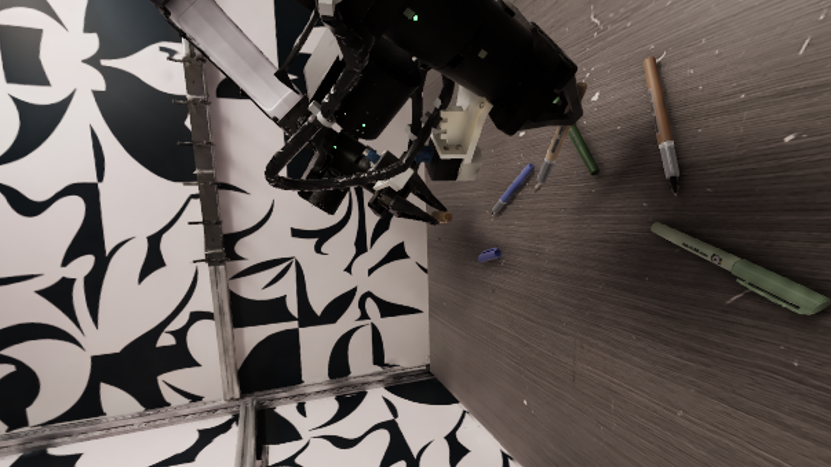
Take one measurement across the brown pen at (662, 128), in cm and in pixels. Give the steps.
True size ≈ 12.5 cm
Edges: (649, 58), (676, 195)
Size in the image = √((676 − 649)² + (195 − 58)²) = 140 px
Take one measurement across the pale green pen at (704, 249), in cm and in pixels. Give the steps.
True size ≈ 7.7 cm
Edges: (653, 223), (734, 264)
Size in the image = √((734 − 653)² + (264 − 223)²) = 91 px
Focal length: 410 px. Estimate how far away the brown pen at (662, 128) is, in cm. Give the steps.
Depth = focal length × true size ÷ size in the image = 410 × 12.5 ÷ 140 = 36.6 cm
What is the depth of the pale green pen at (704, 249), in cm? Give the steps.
Depth = focal length × true size ÷ size in the image = 410 × 7.7 ÷ 91 = 34.7 cm
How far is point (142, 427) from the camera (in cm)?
81.6
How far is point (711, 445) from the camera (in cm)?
34.6
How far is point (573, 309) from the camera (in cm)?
49.4
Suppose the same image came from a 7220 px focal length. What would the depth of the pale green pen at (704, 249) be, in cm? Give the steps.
Depth = focal length × true size ÷ size in the image = 7220 × 7.7 ÷ 91 = 610.9 cm
